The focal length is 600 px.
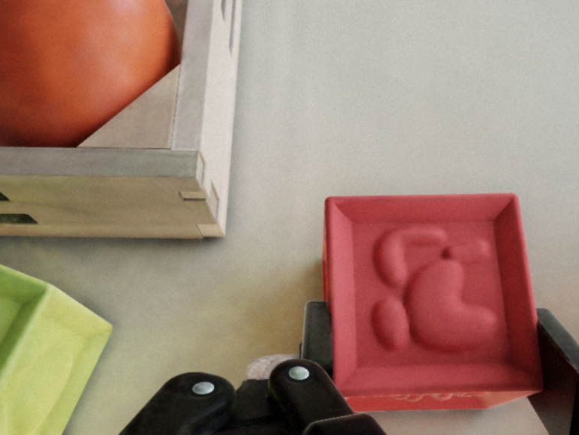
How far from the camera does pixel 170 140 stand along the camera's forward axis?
174mm

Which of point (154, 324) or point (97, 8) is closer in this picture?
point (97, 8)

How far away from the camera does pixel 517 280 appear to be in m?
0.156

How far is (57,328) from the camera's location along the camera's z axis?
0.178 metres

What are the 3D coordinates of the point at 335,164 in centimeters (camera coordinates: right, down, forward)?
(1.7, -2.0, 22.9)

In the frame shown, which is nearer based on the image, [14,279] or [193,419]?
[193,419]

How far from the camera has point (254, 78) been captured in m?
0.245

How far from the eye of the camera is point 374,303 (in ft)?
0.520

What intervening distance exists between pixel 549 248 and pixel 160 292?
14.0 cm

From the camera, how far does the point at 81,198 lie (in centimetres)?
18.7

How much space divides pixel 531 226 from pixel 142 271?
0.466 feet

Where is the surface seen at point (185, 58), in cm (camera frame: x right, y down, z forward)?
(-3.1, -4.8, 18.4)

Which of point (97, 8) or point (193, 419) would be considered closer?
point (193, 419)

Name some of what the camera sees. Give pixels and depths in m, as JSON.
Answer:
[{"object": "red cube", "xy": [438, 295], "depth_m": 0.156}]

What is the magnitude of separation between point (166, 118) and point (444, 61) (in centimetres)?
12.5

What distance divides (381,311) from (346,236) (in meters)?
0.023

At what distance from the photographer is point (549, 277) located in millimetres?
210

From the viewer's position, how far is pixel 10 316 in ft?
0.526
